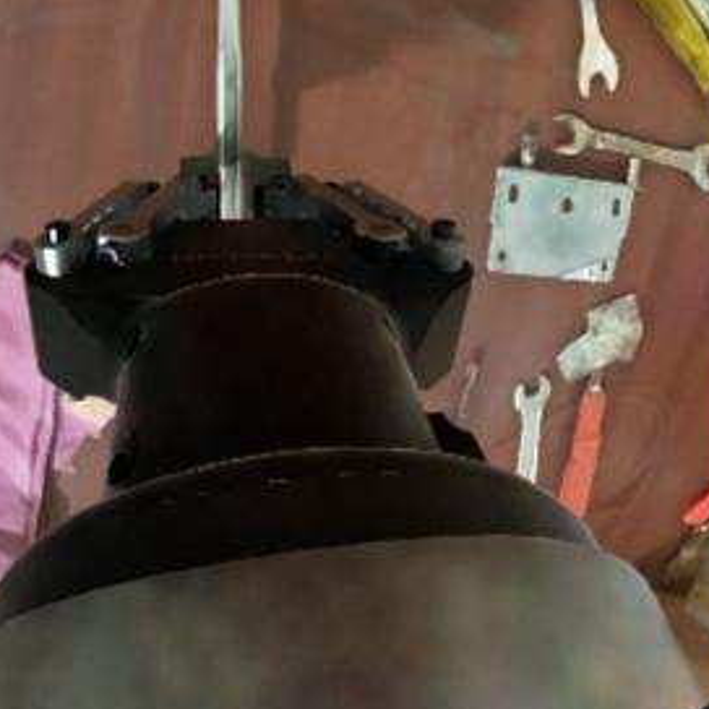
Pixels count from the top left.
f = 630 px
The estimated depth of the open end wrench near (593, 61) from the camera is 11 inches.
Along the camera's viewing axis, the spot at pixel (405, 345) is 5 inches out.
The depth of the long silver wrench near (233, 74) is 8 inches.
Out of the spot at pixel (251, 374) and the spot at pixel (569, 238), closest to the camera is the spot at pixel (251, 374).
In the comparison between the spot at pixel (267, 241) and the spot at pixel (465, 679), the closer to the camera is the spot at pixel (465, 679).
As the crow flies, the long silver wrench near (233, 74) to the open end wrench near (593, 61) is 7 inches.
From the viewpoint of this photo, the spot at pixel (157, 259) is 5 inches away.
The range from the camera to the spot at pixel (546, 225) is 12 inches.
